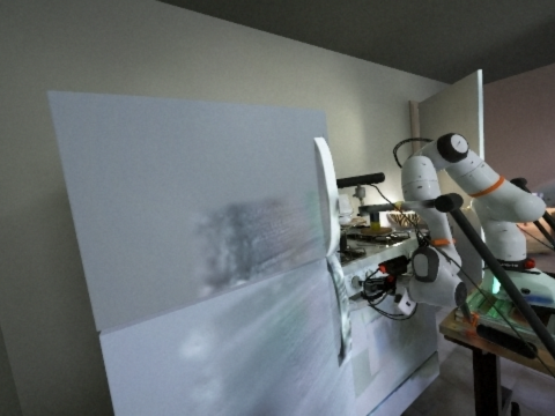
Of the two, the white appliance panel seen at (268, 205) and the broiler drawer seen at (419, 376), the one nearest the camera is the white appliance panel.
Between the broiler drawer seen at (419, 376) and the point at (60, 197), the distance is 81 in.
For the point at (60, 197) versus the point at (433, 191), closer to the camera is the point at (433, 191).
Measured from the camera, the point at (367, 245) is 48 in away.
